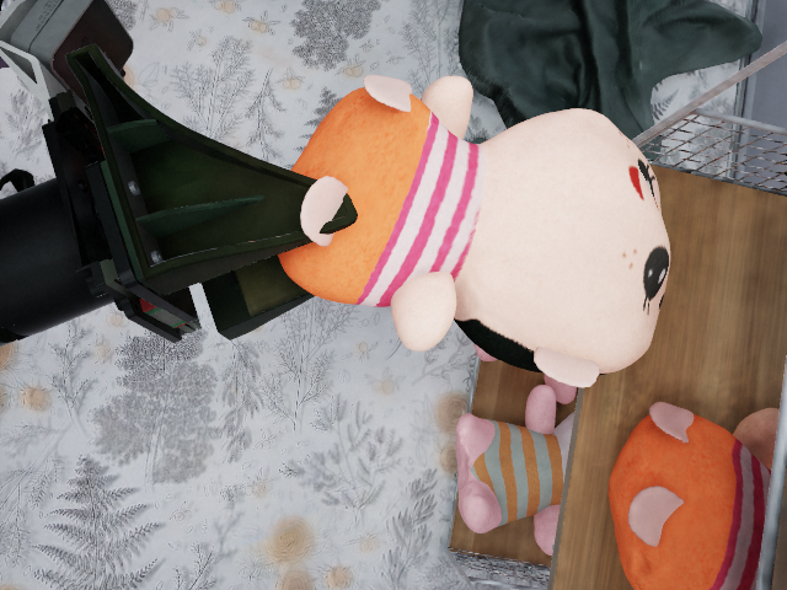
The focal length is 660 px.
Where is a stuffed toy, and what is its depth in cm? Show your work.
Position in the image: (572, 189)
Opposite edges: (312, 185), (670, 265)
Size in the image = √((670 - 312)² + (265 - 185)²) = 367 px
Physical size ≈ 14.2 cm
Distance = focal length × physical size / size in the image = 660 × 14.2 / 367 = 25.5 cm
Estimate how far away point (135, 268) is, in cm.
22.7
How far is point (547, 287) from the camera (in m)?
0.251
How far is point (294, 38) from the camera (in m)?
0.622
